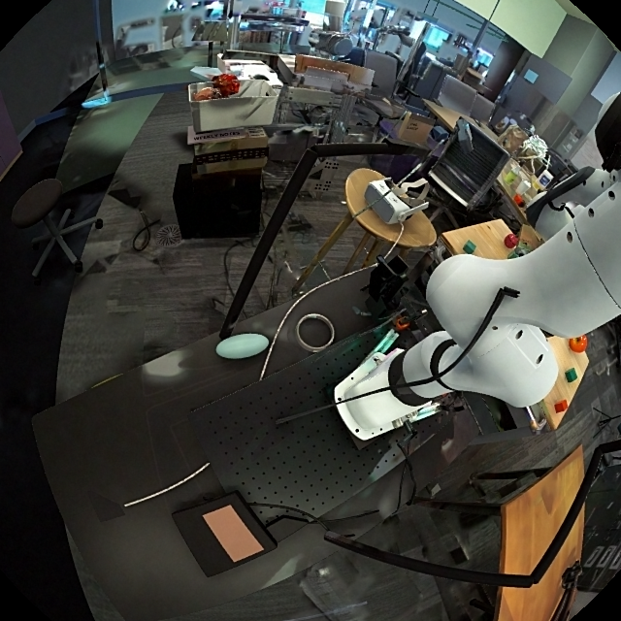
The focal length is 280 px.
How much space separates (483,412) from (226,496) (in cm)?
84.3

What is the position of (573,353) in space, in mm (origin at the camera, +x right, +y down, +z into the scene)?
(971, 159, 691)

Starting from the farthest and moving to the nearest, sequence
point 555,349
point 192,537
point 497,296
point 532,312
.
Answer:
point 555,349, point 192,537, point 497,296, point 532,312

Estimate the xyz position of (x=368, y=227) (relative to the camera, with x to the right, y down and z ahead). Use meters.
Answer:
(0.190, -0.274, 0.877)

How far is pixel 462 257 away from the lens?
1.068 ft

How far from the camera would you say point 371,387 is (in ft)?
1.737

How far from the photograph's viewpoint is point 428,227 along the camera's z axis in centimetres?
92.9

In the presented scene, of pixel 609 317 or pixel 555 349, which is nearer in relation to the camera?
pixel 609 317

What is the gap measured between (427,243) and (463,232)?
0.132 m

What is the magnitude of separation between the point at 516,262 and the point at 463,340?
0.124 meters

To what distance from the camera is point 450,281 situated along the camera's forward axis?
31.8 cm

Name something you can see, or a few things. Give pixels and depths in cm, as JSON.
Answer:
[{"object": "pale turquoise ellipsoid", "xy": [248, 342], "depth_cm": 60.7}, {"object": "wooden stool", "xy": [354, 201], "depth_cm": 92.3}, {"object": "circular band", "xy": [301, 343], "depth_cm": 67.0}, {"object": "white vr headset", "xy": [385, 208], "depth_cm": 85.4}]

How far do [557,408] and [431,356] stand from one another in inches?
23.38

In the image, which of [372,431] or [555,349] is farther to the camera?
[555,349]

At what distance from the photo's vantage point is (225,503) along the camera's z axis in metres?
0.447

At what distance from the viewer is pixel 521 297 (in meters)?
0.234

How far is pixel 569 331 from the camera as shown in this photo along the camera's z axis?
0.639 feet

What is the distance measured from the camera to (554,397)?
586mm
